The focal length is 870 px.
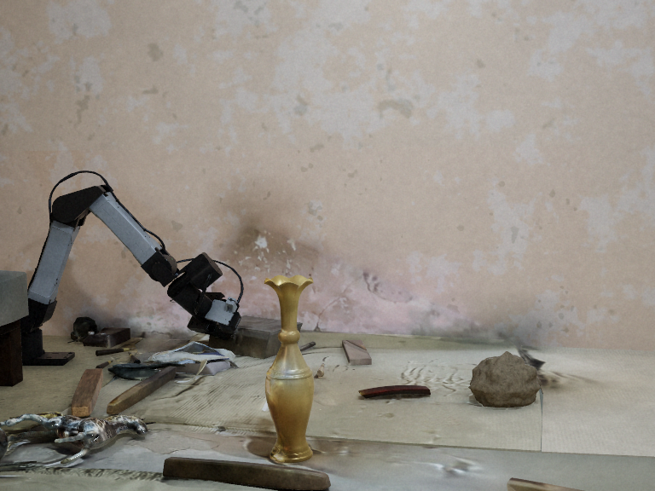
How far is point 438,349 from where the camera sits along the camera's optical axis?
217.3cm

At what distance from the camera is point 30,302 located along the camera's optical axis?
202.4 cm

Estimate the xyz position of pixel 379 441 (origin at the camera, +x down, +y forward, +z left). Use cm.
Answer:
(33.7, 149.8, -9.0)

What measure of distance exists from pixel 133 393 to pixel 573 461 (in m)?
0.829

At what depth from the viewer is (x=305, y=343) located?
2.239 m

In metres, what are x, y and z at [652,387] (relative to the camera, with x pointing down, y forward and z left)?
(0.296, 1.817, -0.676)

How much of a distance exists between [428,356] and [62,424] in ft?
3.022

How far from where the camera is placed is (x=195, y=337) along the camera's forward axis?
227.8cm

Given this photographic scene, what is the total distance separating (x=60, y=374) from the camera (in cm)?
196.0

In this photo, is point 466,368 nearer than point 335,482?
No

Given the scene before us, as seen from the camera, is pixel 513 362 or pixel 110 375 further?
pixel 110 375

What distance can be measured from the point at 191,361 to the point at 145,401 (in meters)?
0.256

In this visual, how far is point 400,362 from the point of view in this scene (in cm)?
203.9

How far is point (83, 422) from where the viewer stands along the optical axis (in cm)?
147.5

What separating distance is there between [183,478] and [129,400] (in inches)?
15.69

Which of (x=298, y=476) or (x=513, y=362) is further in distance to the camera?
(x=513, y=362)

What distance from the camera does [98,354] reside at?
6.959 ft
